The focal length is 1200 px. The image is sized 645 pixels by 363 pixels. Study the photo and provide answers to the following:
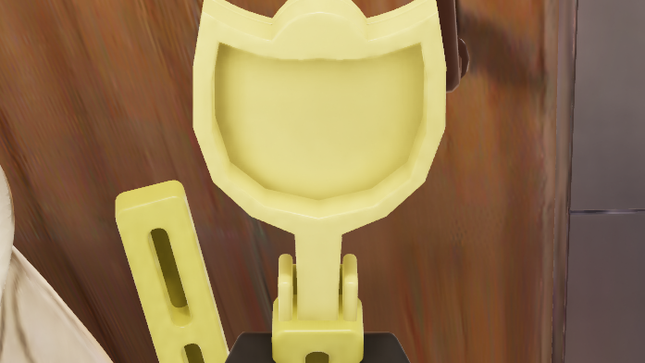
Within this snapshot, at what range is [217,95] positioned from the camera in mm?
111

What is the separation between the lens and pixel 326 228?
116 mm

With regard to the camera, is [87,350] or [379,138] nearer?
[379,138]

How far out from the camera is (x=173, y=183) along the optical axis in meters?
0.160

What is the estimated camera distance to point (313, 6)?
10.4cm

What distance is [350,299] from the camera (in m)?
0.121

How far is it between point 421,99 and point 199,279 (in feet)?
0.196

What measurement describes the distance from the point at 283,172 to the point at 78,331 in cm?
10.0

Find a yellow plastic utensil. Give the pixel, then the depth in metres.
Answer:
(306,79), 0.110 metres

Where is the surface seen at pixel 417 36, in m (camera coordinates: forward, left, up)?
(0.104, -0.008, 0.012)

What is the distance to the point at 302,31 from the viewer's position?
0.340 ft

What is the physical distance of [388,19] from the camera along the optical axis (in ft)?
0.349

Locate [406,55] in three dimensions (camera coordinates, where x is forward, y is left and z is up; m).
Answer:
(0.109, -0.008, 0.011)

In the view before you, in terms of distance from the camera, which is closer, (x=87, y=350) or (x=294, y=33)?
(x=294, y=33)

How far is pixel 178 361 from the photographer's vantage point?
165 mm
